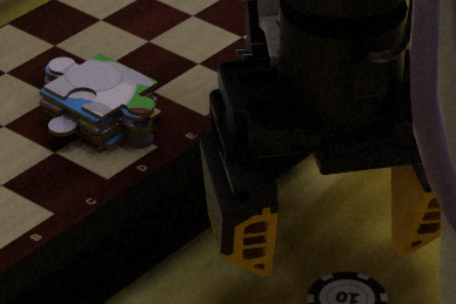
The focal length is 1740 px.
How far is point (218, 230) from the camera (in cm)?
80.1
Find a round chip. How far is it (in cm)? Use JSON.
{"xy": [367, 298], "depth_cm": 85.9}
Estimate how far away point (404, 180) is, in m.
0.831
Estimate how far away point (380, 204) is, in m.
0.930
